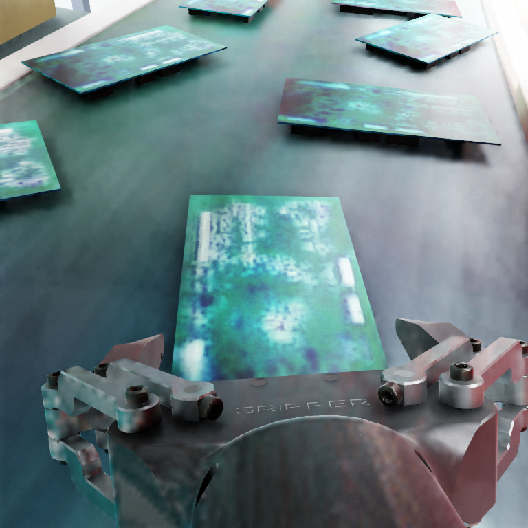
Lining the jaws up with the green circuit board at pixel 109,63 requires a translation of 150mm left and 183mm up.
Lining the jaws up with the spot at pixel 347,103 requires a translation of 76mm right and 138mm up.
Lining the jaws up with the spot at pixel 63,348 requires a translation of 104mm left and 13mm down.
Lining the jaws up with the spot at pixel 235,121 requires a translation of 25mm left and 121mm up.
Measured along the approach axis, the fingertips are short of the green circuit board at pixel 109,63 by 288mm.
